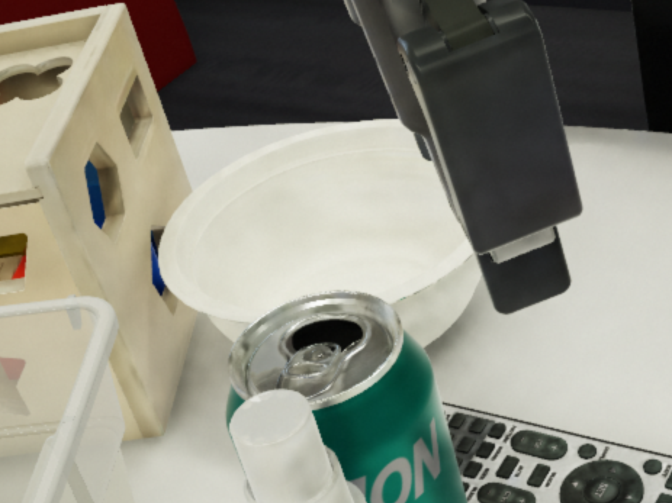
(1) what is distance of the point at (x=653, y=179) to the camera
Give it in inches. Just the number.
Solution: 25.5
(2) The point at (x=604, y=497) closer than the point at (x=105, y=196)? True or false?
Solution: True
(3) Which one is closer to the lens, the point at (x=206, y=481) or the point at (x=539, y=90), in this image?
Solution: point at (x=539, y=90)
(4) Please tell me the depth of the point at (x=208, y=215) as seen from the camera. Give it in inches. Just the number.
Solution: 24.2
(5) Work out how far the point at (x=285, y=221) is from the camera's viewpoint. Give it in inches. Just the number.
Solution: 25.4
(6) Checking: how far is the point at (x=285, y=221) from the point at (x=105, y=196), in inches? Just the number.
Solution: 4.1
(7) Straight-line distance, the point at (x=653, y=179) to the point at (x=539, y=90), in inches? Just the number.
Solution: 15.2
